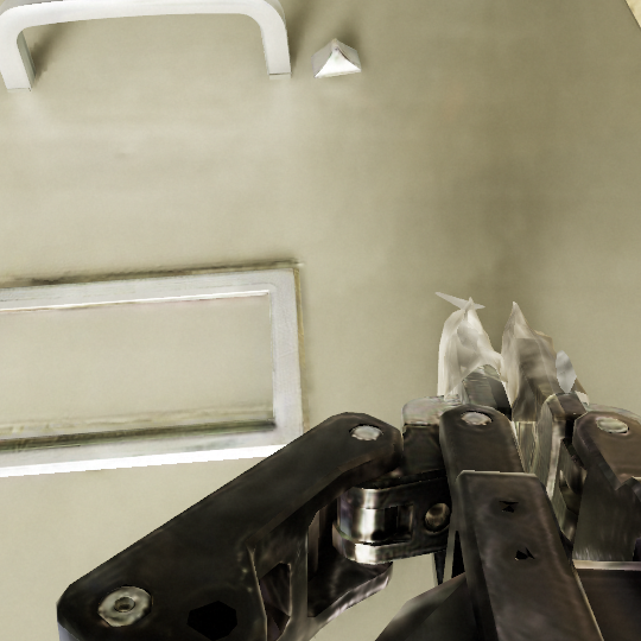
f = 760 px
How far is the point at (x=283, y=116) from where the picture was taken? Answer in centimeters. 24.6 centimeters
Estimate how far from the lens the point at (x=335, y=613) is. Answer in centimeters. 11.7 centimeters
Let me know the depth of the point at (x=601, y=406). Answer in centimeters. 14.3 centimeters
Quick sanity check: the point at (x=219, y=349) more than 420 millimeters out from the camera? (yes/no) no
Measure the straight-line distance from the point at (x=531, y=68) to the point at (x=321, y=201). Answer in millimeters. 96 millimeters
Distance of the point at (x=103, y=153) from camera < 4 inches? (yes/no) no
